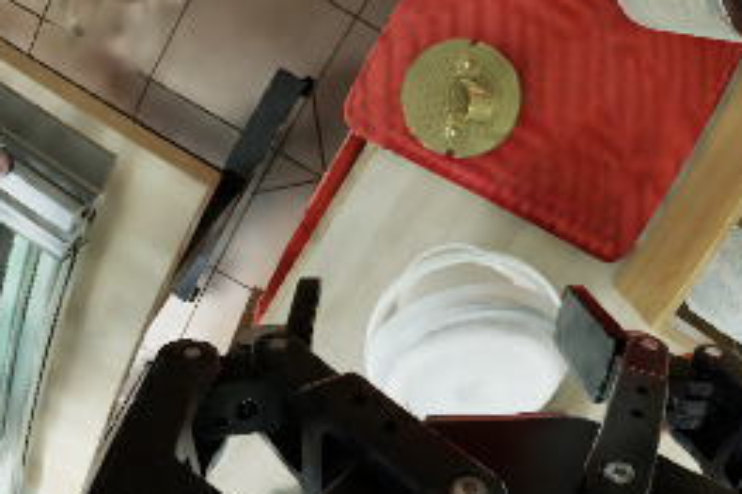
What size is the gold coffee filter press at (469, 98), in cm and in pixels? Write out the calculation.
Real size ≈ 6.0 cm
Edges: (400, 98), (521, 98)
Apparent size = 521 − 400 = 121 px
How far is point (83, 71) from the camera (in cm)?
107.6
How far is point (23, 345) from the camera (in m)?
0.299
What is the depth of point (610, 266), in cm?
28.0
